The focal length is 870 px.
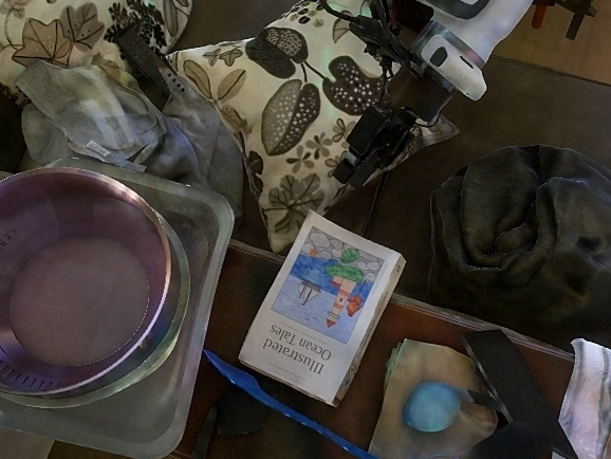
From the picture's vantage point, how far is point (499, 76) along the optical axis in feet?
6.10

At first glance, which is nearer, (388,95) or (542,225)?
(542,225)

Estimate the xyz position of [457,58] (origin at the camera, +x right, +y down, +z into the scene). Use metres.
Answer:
(0.178, -0.200, 1.011)

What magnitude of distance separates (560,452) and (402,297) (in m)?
0.68

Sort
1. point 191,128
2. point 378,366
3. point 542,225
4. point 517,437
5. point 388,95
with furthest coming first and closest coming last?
point 191,128, point 388,95, point 542,225, point 378,366, point 517,437

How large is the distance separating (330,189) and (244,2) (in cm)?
56.2

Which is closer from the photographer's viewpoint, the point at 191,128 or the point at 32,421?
the point at 32,421

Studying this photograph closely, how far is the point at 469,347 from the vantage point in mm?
985

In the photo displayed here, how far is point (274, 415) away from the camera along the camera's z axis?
101.6 cm

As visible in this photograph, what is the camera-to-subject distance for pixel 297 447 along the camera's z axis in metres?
1.00

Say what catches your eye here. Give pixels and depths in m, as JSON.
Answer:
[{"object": "purple metallic container", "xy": [38, 315], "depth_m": 0.947}, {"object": "white book", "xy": [294, 317], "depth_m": 1.031}, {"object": "dark grey remote", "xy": [158, 67], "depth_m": 1.792}, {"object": "dark blanket", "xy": [568, 212], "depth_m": 1.520}]

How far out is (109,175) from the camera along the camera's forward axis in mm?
1063

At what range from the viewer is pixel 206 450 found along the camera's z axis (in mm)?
1008

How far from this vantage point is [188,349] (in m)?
1.00

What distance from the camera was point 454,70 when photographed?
1.00m

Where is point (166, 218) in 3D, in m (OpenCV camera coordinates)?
(-0.173, -0.014, 1.086)

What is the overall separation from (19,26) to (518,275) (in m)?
1.03

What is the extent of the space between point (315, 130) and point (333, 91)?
83 mm
